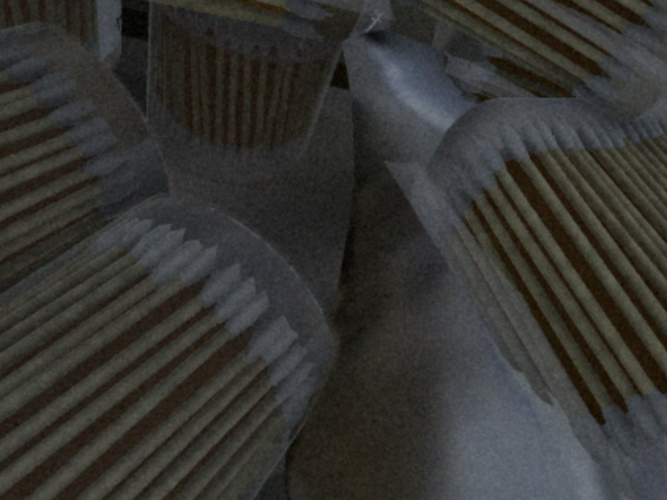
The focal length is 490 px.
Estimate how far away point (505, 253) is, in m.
0.10
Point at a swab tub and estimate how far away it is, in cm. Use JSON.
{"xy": [251, 131], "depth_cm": 14.9}
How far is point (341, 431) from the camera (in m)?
0.09
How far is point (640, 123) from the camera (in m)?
0.12
